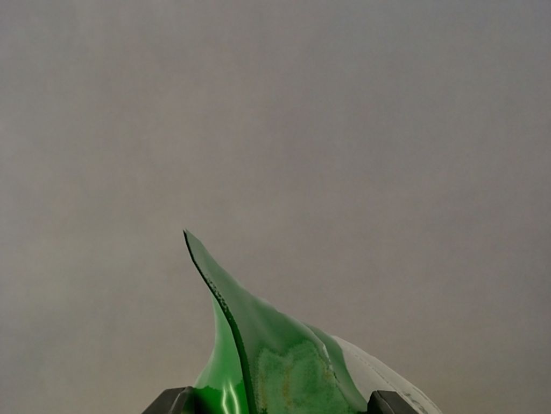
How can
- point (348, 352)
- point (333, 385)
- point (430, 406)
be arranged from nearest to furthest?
point (333, 385) < point (348, 352) < point (430, 406)

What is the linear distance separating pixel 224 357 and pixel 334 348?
42mm

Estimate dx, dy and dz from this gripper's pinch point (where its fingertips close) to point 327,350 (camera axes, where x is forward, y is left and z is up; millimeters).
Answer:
(17, -8, -1)

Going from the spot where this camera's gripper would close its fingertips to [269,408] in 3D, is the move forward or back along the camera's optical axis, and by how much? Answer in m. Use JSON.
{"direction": "back", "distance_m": 0.020}

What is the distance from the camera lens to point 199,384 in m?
0.116

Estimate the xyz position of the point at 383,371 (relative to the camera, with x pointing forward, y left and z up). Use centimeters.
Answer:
(15.8, -2.7, -4.1)

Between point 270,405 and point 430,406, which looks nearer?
point 270,405

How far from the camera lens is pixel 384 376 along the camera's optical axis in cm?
15.5

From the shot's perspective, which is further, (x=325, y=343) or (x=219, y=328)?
(x=325, y=343)

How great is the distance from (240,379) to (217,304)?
0.040 ft

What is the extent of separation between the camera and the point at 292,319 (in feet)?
0.393

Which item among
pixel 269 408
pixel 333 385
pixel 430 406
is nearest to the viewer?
pixel 269 408

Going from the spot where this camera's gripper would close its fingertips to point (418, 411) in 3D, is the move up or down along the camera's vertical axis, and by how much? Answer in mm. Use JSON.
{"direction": "down", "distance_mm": 19}

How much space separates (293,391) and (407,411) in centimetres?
2.0

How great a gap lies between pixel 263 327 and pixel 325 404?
0.065 feet

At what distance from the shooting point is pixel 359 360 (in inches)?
5.62

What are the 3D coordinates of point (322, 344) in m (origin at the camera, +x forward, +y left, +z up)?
(0.119, -0.009, -0.026)

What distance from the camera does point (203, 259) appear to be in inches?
3.84

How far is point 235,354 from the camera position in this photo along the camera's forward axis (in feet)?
0.324

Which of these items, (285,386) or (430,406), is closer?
(285,386)

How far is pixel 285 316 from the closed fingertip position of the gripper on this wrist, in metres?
0.009

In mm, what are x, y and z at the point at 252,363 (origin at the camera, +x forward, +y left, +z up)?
(97, 4, -24)

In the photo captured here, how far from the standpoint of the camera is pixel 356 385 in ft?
0.431

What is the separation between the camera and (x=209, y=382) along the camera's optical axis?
106mm

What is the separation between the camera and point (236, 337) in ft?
0.297
